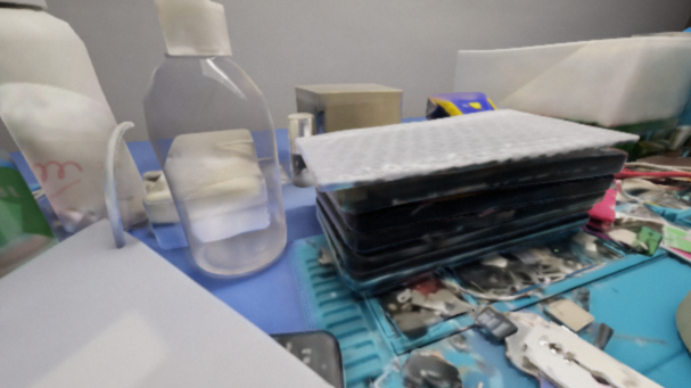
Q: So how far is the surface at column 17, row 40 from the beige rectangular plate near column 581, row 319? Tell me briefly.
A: About 11.8 in apart.
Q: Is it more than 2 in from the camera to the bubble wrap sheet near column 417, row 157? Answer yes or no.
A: yes
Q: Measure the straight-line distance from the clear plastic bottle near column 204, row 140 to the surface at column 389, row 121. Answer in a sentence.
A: The distance is about 7.1 in.
